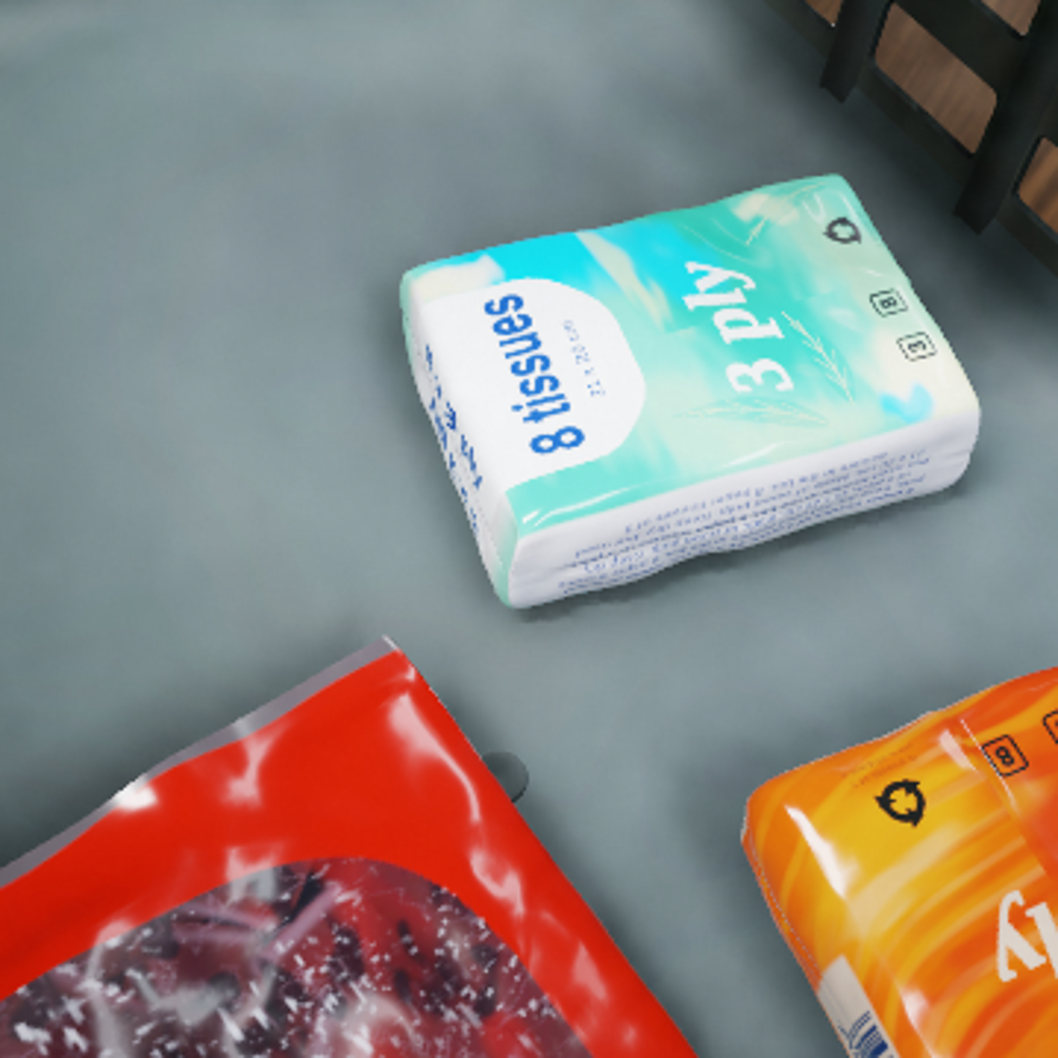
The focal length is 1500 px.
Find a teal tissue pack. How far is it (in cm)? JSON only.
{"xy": [603, 351], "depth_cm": 21.1}
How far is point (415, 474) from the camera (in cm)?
22.8
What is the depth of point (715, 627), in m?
0.22
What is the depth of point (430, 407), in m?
0.23
